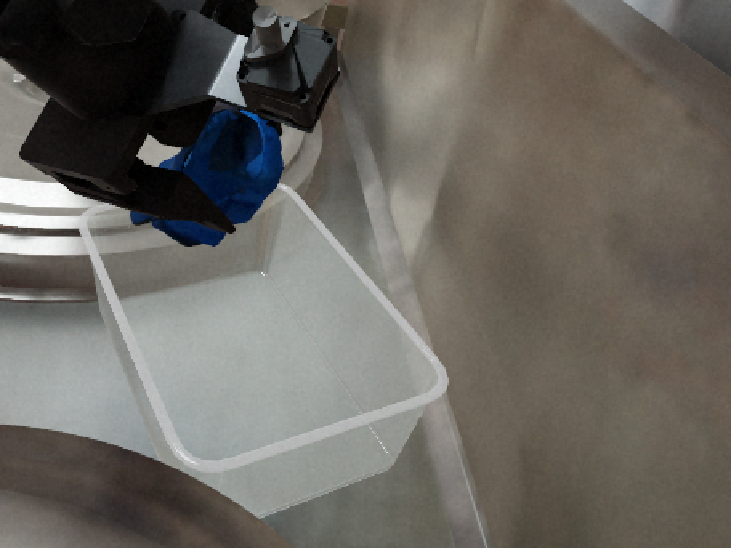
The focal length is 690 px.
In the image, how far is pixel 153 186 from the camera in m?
0.269

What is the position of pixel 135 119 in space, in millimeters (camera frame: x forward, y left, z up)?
(245, 87, 58)

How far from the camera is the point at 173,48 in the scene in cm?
24.6

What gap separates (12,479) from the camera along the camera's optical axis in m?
0.283

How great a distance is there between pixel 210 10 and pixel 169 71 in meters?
0.035

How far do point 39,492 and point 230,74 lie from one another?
0.193 metres

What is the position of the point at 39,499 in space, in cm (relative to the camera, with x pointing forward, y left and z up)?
(27.8, 13.8, -9.5)

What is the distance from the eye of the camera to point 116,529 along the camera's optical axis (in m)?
0.278

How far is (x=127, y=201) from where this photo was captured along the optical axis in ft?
0.889

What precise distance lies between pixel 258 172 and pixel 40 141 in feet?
0.307

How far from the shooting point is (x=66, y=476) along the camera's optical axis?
0.295 meters

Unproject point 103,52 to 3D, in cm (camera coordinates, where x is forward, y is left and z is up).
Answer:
(22.9, 9.4, 7.9)

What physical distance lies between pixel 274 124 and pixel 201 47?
0.326 ft

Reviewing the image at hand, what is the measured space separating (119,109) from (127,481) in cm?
16.7

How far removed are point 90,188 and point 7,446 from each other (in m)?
0.128

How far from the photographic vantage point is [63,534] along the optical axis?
0.270 m

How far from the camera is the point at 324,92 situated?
0.747ft

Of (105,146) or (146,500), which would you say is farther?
(146,500)

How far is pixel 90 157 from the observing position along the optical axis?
247mm
